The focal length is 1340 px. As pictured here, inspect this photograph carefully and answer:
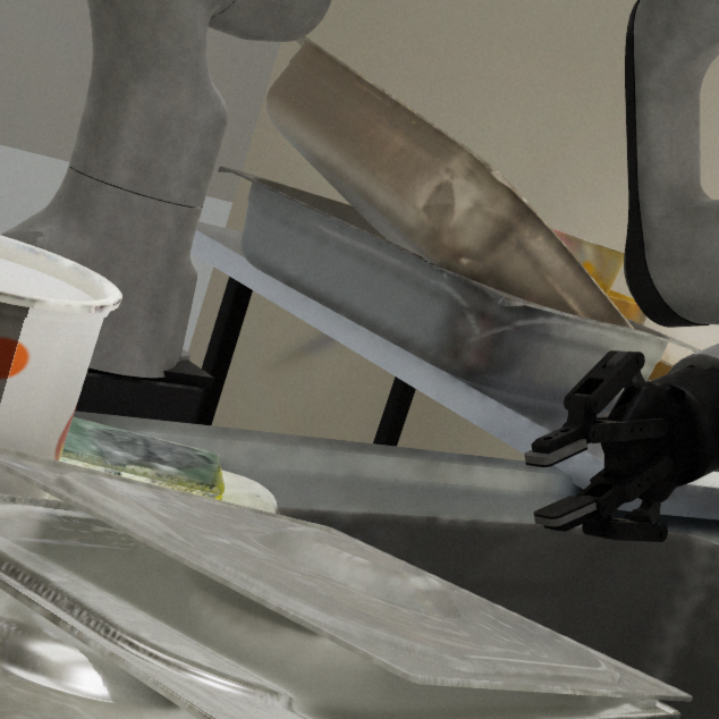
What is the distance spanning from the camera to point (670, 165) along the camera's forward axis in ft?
3.290

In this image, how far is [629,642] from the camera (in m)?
1.161

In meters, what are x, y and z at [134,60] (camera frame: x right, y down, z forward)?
(-0.168, -0.224, 1.019)

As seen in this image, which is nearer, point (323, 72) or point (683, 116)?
point (683, 116)

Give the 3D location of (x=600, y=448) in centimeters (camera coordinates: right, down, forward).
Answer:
(22.4, 8.3, 123.5)

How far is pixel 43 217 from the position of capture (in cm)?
109.2

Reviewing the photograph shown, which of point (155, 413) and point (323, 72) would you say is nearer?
point (155, 413)

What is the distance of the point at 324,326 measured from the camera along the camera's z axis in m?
1.509

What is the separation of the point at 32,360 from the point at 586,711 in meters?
0.313

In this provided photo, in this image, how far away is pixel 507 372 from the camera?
1.283m

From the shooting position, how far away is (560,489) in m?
1.156

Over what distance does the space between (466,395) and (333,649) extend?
2.479 feet

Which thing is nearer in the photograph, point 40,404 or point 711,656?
point 40,404

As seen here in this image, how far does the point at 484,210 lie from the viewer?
1256 millimetres

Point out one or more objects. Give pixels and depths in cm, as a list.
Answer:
- grey rectangular pan (450, 341): 128.7 cm
- rectangular lid (339, 593): 57.8 cm

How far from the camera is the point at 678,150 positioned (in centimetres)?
100.4

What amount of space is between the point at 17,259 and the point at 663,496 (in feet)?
1.454

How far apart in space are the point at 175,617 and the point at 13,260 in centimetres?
30.8
